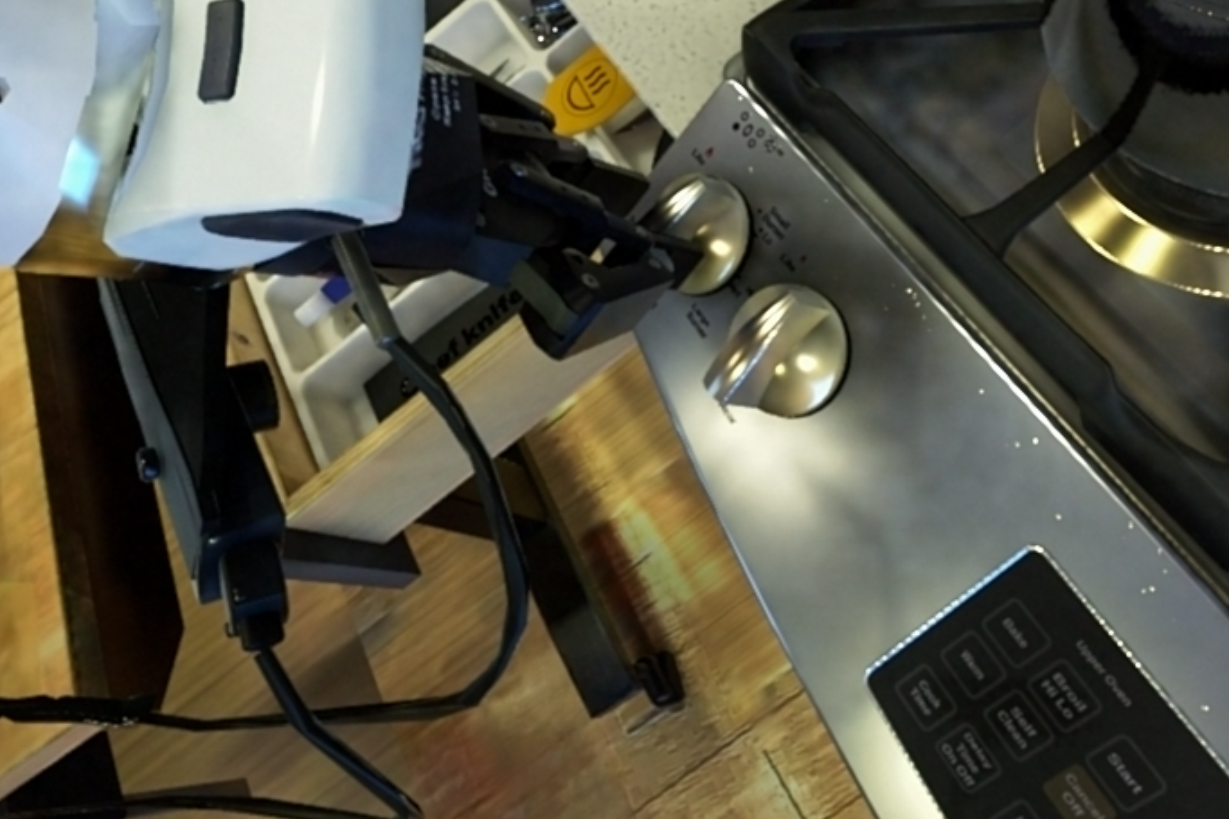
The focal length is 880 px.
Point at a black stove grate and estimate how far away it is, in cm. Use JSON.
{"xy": [1199, 494], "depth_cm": 26.8}
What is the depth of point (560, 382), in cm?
58.1
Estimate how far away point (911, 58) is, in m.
0.402
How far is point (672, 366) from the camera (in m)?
0.399
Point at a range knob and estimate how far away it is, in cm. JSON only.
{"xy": [794, 366], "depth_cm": 34.0}
